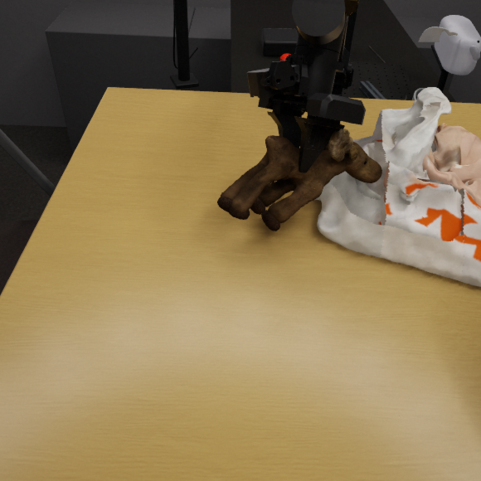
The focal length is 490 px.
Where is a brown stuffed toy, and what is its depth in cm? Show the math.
Location: (281, 157)
Endpoints: (221, 208), (355, 142)
Size in pixels = √((355 - 221)² + (208 - 142)²) = 149 px
Real size ≈ 19.8 cm
Distance = focal length × real size / size in pixels = 490 × 19.8 / 149 = 65.1 cm
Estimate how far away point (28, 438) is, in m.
0.445
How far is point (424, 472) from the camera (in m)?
0.440
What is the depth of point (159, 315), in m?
0.559
